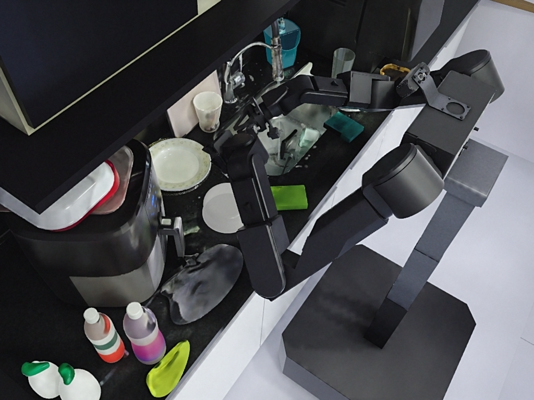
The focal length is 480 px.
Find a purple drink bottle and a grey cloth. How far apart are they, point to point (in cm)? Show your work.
Purple drink bottle: pixel (154, 348), depth ≈ 108.3 cm
Grey cloth: pixel (218, 262), depth ≈ 128.0 cm
Gap in the image plane ≈ 21.0 cm
Depth gap = 128.0 - 108.3 = 19.7 cm
Total distance = √(gap in the image plane² + depth gap²) = √(21.0² + 19.7²) = 28.8 cm
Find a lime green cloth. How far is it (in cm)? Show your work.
Position in the image: (164, 382)
Edge pixels: (161, 359), (180, 378)
Span in pixels = √((180 - 161)² + (378 - 359)²) = 27 px
Real span ≈ 6.3 cm
Depth = focal length × real span / span in pixels = 480 × 6.3 / 27 = 112.0 cm
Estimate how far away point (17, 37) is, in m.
0.52
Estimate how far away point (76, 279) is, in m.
1.07
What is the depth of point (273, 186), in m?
1.49
